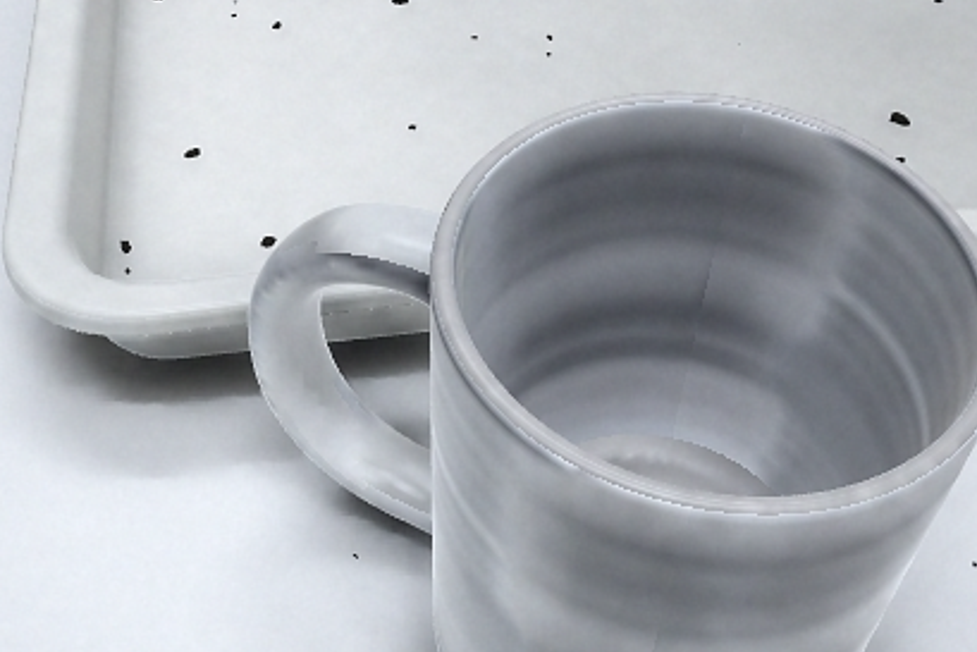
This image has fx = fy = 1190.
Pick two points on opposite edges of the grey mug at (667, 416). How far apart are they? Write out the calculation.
Actual span ≈ 9.8 cm
Endpoints: (432, 567), (967, 225)
Apparent span = √((967 − 432)² + (567 − 225)²) = 635 px
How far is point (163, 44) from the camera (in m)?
0.330
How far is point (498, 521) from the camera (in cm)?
16.0
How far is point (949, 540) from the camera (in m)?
0.253
